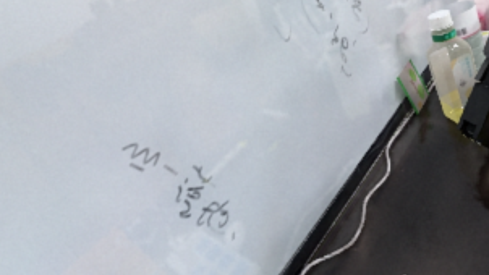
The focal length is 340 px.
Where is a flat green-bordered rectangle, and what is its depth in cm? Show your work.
Position in the image: (410, 80)
Edges: (403, 68), (423, 104)
Apparent span = sqrt((423 - 403)^2 + (104 - 68)^2) = 41 px
True span: about 10.7 cm
Depth = focal length * true span / apparent span = 340 * 10.7 / 41 = 88.7 cm
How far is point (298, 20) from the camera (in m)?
0.603
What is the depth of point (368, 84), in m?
0.746
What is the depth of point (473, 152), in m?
0.652
